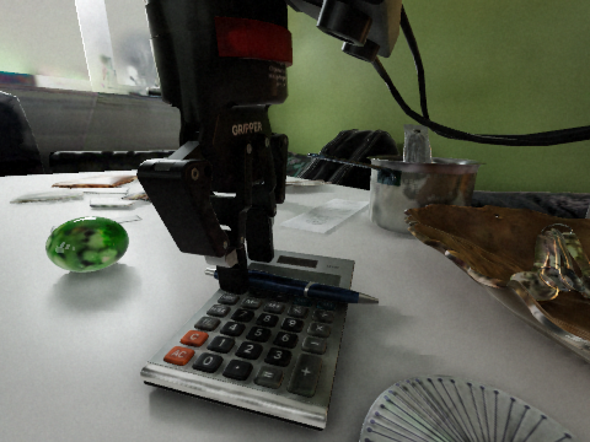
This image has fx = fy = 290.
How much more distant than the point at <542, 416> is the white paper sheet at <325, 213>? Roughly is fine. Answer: Something like 16 inches.
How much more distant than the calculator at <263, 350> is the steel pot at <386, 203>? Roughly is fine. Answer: Something like 10 inches.
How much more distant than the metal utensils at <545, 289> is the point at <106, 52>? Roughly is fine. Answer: Something like 55 inches.
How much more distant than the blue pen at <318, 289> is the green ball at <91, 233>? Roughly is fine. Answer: Something like 3 inches.
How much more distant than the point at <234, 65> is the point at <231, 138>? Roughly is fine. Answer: Something like 1 inch.
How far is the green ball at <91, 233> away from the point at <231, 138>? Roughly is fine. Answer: approx 8 inches
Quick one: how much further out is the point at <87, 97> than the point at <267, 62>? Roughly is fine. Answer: I'd say 56 inches.
